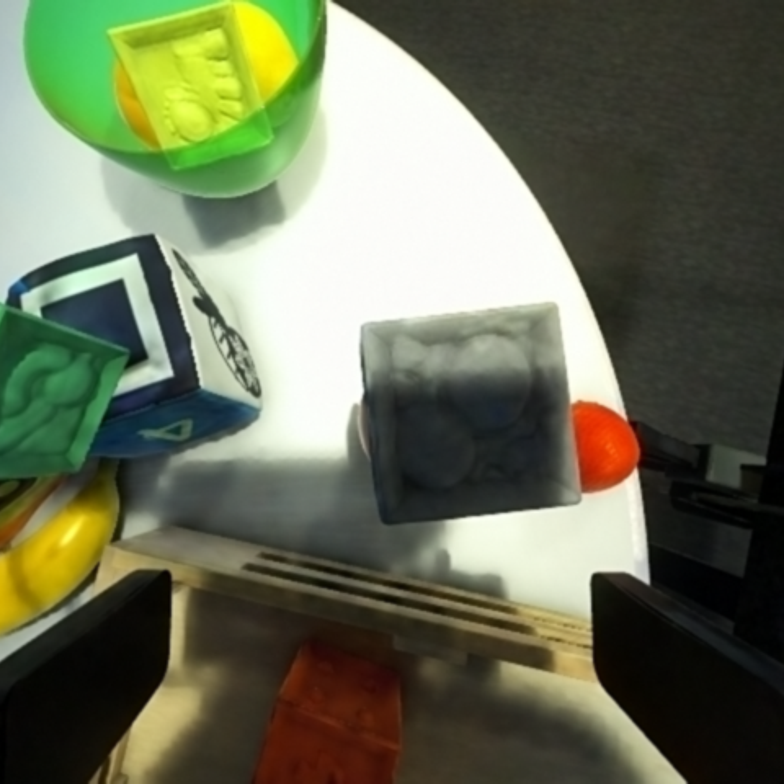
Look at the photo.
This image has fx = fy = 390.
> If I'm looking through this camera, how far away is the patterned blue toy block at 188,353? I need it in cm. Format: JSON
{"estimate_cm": 15.9}
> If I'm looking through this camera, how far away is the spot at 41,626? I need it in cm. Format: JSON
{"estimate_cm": 22.3}
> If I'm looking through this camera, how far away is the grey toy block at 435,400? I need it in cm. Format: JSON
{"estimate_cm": 10.5}
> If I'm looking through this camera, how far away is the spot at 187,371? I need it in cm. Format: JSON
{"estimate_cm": 15.8}
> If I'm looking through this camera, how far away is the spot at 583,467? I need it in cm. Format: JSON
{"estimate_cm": 17.4}
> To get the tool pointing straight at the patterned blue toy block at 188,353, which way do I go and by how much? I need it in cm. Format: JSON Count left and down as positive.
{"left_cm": 7.6, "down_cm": -6.7}
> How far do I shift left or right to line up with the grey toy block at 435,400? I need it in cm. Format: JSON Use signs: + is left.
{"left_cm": -1.6}
